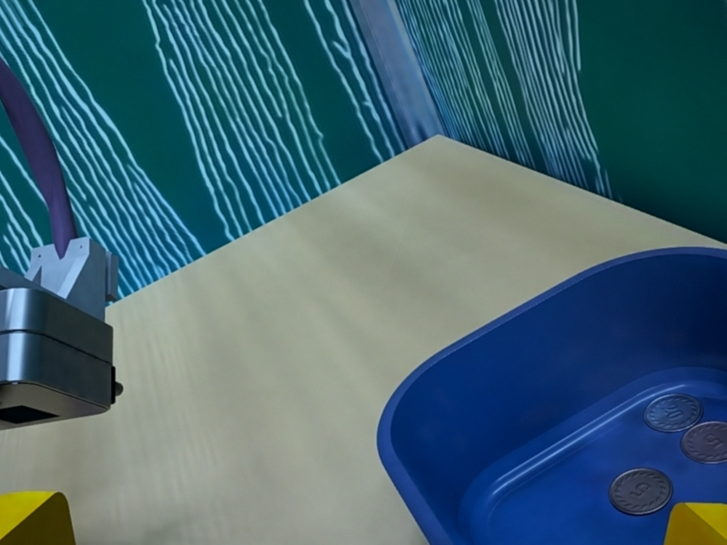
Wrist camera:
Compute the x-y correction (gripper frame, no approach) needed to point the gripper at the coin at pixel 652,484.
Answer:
11.5 cm to the right and 14.8 cm down
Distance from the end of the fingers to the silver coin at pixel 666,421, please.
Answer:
28.3 cm
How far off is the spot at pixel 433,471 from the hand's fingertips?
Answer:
24.3 cm
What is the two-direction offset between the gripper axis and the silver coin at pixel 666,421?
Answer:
13.0 cm to the right and 14.1 cm down
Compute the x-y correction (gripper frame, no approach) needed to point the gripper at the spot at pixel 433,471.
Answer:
3.1 cm to the right and 15.2 cm down
